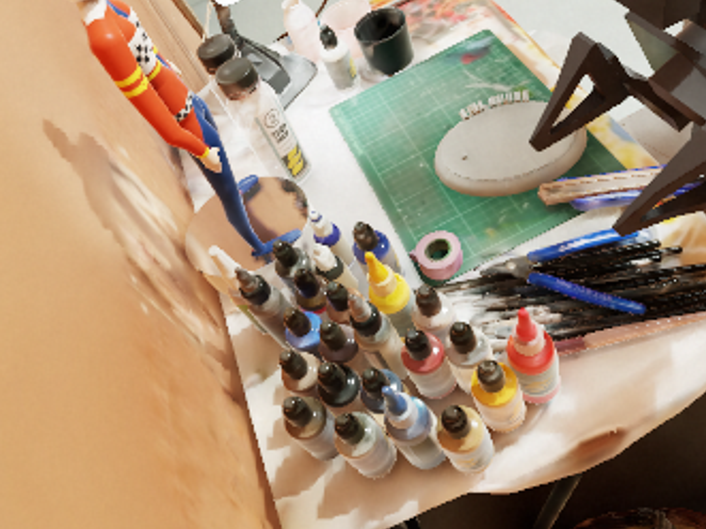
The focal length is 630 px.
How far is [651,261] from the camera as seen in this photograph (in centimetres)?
51.8

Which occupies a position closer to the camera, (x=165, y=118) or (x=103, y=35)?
(x=103, y=35)

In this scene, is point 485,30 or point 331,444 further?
point 485,30

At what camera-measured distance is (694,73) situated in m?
0.350

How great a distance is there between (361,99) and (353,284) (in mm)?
271

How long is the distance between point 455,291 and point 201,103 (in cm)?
27.4

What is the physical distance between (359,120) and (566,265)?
12.30 inches

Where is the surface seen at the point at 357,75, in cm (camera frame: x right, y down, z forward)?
(0.5, -23.1, 75.8)

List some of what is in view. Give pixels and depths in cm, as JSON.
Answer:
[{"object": "small plastic bottle", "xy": [297, 26], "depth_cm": 76.8}, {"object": "yellow-orange paint bottle", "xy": [504, 402], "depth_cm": 44.3}, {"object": "clear bottle", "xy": [274, 150], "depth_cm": 65.5}, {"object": "paintbrush", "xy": [568, 333], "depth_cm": 50.6}]

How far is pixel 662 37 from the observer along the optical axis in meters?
0.369

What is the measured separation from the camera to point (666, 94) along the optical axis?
1.190 feet

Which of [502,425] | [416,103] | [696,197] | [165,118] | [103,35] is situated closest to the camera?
[696,197]

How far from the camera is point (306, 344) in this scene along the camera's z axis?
52.0 centimetres

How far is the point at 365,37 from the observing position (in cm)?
76.8

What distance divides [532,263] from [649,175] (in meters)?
0.132

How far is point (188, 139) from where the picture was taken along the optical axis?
45.2 cm

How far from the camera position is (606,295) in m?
0.506

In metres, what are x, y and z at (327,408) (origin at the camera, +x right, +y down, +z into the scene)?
(-0.020, 0.113, 0.499)
